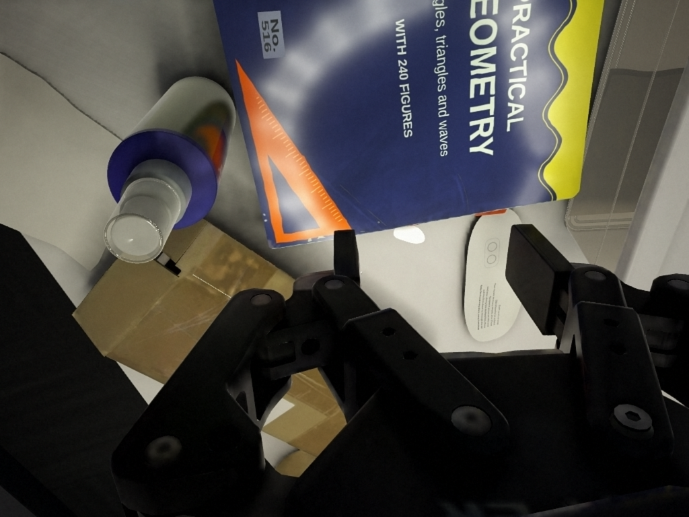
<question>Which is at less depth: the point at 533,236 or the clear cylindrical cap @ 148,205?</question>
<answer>The point at 533,236</answer>
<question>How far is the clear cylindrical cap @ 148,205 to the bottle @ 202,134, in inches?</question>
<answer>2.7in</answer>
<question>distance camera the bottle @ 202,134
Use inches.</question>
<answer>9.6in</answer>
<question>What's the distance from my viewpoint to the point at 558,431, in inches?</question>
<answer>3.2in</answer>
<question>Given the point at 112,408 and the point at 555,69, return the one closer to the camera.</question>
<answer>The point at 555,69</answer>
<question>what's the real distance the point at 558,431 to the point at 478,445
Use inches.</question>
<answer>0.8in</answer>
